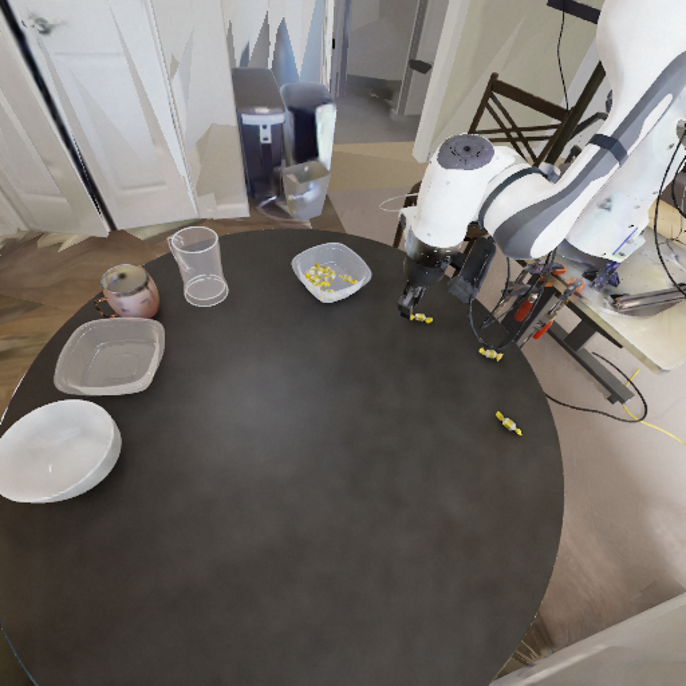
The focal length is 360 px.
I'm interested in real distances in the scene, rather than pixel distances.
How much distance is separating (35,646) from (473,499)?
66.3cm

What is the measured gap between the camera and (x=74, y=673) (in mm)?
451

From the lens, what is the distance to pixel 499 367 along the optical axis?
2.659ft

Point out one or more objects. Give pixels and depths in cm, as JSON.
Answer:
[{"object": "empty clear plastic container", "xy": [103, 357], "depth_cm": 72.3}, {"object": "clear lunchbox", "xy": [343, 256], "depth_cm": 93.7}, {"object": "white bowl", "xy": [36, 466], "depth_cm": 57.0}, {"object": "clear glass mug", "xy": [208, 283], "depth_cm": 78.2}, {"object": "copper mug", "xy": [122, 279], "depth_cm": 77.3}]

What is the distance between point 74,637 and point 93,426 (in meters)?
0.30

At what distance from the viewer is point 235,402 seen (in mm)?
693

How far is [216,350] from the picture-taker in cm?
76.1

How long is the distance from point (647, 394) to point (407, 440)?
5.646ft

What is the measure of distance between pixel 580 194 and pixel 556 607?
1342mm

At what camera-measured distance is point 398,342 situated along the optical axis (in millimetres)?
825

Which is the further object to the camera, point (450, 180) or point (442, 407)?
point (442, 407)

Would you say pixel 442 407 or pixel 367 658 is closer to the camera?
pixel 367 658

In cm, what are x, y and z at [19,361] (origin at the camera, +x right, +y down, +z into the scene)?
(-137.0, 7.7, 150.7)

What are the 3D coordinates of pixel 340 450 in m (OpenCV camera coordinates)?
(-0.004, 0.199, 0.658)

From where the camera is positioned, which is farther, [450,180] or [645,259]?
[645,259]

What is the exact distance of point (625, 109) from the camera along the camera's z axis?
398mm

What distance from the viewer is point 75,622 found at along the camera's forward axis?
1.574 ft

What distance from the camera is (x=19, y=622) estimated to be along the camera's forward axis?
1.555ft
